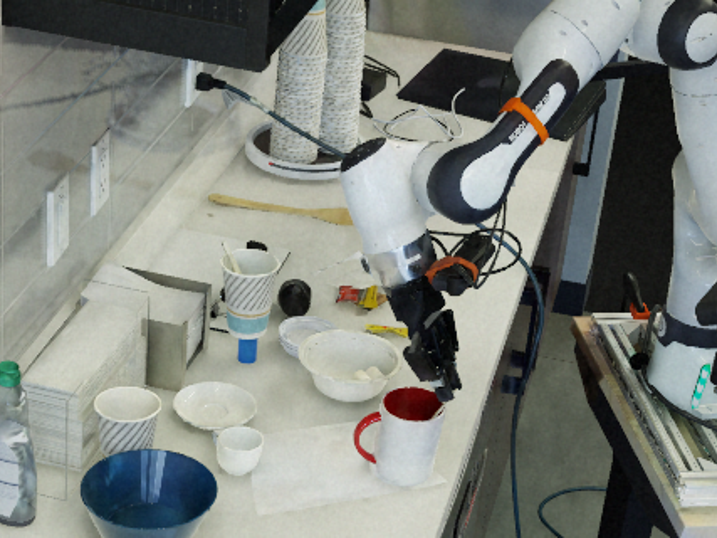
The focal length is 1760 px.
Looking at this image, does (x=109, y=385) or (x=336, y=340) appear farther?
(x=336, y=340)

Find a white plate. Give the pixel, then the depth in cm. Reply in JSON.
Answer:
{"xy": [217, 399], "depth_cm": 254.4}

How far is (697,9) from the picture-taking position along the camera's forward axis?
2.333 metres

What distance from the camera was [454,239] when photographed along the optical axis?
121.55 inches

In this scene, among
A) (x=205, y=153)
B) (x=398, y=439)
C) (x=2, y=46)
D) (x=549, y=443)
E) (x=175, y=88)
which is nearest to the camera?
(x=2, y=46)

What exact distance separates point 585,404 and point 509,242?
50.52 inches

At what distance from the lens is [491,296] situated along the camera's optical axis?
291.5 cm

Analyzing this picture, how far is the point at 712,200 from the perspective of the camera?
2.523 metres

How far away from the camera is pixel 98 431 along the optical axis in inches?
94.46

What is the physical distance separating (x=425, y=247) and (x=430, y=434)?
0.867 ft

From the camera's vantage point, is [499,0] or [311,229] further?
[499,0]

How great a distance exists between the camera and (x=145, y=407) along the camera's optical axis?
2359 mm

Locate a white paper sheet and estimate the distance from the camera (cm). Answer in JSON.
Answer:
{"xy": [328, 449], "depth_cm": 247.1}

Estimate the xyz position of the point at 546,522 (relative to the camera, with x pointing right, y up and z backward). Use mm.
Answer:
(408, -548, -3829)

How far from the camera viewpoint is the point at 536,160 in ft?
11.224

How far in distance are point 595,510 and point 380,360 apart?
1.406 meters

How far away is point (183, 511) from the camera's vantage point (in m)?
2.301

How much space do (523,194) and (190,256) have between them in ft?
2.270

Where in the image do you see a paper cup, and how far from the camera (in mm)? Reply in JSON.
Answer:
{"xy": [254, 281], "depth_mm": 2564}

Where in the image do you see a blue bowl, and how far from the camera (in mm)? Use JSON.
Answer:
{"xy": [130, 483], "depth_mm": 2308}

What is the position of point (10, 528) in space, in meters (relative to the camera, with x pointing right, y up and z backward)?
(-0.443, -0.330, -2.247)
